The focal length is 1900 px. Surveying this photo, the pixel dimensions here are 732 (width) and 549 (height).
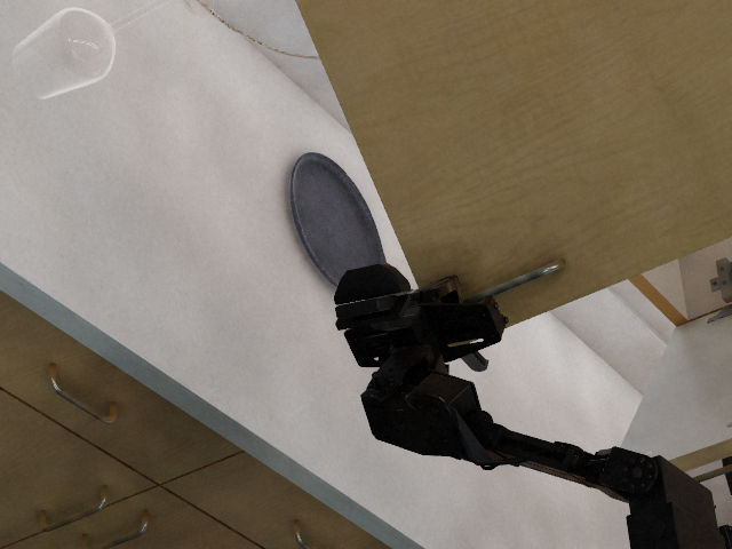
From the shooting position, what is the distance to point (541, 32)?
179.6cm

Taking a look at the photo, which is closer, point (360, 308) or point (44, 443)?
point (360, 308)

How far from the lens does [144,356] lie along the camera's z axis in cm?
203.7

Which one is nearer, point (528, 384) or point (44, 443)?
point (44, 443)

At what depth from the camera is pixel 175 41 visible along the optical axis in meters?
2.341

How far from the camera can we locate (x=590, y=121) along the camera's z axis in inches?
70.48

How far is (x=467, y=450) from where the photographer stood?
5.138ft

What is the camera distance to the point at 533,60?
180.4cm

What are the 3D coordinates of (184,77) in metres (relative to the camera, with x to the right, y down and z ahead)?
(-0.222, -0.242, 2.328)

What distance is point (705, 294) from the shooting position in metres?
2.497

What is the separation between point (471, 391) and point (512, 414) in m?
1.166

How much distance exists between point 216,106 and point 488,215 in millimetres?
621

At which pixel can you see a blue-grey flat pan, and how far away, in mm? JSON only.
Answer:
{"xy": [339, 208], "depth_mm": 2536}

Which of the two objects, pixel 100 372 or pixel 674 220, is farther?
pixel 100 372

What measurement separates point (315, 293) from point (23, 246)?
1.827 ft

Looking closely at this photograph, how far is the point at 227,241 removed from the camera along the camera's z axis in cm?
226.9

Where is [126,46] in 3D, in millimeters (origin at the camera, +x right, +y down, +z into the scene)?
(-282, -269, 2239)

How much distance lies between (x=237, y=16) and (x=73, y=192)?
0.513m
